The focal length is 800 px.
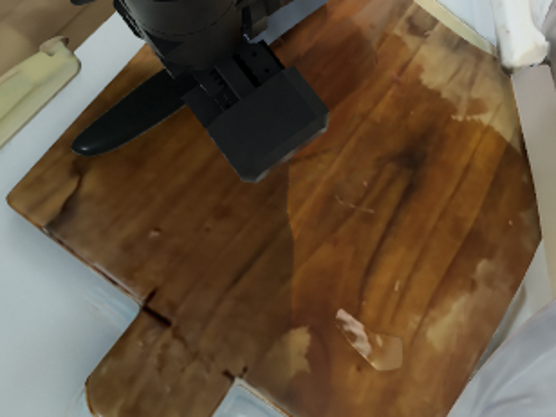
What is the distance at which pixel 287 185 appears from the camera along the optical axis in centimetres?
53.6

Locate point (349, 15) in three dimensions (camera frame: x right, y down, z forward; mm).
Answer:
(52, -142, 579)

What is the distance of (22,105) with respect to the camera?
545 mm

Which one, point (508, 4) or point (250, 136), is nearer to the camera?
point (250, 136)

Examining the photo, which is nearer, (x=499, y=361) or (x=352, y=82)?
(x=499, y=361)

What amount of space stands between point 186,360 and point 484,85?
0.944 ft

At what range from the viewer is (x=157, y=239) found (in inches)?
20.16

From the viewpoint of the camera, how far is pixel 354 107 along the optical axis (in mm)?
560

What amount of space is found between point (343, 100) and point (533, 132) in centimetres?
14.0

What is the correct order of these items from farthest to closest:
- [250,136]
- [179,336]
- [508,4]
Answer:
[508,4]
[179,336]
[250,136]

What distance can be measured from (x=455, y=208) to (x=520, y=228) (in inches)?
1.93

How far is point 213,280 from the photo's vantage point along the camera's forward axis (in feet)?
1.674

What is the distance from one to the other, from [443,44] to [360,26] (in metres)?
0.064

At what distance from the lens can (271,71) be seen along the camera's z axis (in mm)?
452

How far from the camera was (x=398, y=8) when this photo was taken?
1.929 feet

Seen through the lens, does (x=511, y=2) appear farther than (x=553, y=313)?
Yes

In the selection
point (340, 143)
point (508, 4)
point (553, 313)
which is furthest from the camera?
point (508, 4)

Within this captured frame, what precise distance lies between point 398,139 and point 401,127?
0.034 ft

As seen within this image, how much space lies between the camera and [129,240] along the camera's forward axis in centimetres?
50.9

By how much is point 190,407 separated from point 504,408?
251 millimetres

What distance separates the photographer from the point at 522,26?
23.27 inches

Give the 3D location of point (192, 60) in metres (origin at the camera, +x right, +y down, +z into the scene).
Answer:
(-0.046, -0.080, 0.427)

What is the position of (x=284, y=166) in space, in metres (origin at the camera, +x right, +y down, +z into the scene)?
(0.004, -0.028, 0.539)
